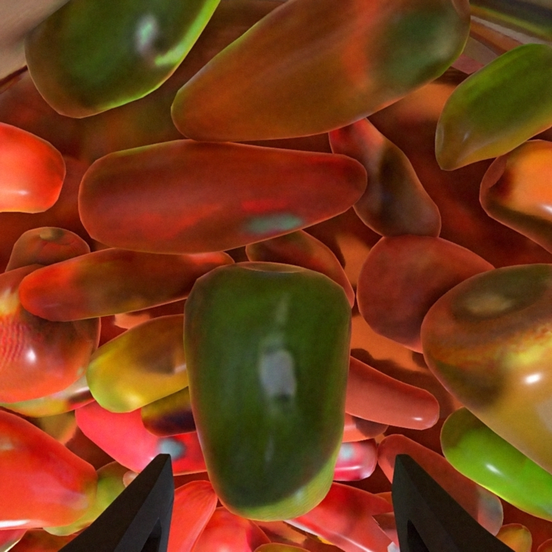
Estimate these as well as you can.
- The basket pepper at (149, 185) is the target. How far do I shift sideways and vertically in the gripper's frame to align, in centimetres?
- 3.3 cm left, then 6.7 cm up.
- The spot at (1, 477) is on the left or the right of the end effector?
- Left.
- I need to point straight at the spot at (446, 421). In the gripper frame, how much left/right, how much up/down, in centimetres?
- 6.0 cm right, then 2.5 cm down.
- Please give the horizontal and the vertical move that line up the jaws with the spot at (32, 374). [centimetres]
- 7.3 cm left, then 1.2 cm up.
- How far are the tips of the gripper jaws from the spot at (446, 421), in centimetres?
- About 8.0 cm.
